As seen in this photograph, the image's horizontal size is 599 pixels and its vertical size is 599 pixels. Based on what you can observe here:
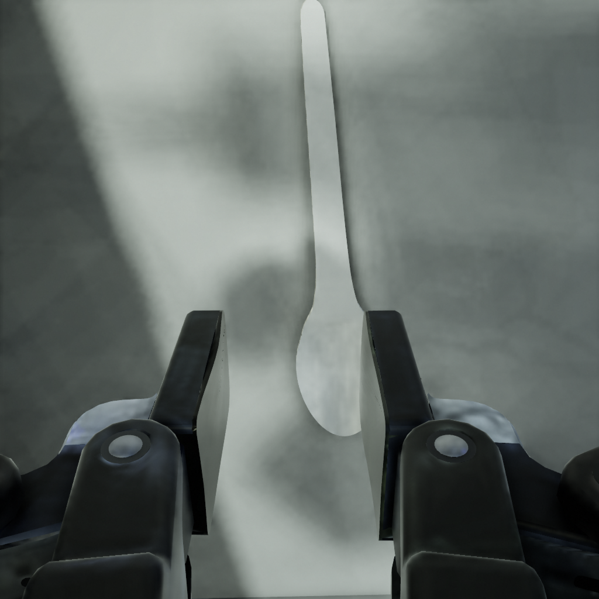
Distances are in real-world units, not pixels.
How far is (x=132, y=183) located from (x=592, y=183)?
14.9cm

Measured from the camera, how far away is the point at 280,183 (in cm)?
21.4

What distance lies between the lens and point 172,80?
202mm

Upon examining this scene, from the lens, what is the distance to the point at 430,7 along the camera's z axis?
183 millimetres

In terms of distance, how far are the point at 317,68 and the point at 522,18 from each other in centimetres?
5.9

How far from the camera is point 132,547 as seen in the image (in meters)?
0.065

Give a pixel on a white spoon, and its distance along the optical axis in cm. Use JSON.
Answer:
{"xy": [337, 379], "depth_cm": 24.5}

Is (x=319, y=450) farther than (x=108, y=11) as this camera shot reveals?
Yes

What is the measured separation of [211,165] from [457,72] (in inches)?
3.24

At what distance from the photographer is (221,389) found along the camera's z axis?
0.372ft

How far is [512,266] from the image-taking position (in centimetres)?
21.9

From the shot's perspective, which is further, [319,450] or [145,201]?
[319,450]

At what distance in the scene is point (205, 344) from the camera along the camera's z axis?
108 mm

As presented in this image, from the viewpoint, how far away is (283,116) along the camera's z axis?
203 millimetres

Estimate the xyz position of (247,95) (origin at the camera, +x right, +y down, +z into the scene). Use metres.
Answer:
(-0.016, -0.063, 0.201)

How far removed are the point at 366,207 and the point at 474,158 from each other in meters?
0.037

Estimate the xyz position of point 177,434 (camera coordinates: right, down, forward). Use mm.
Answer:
(-17, 18, 89)

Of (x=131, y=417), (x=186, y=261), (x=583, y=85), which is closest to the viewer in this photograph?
(x=131, y=417)
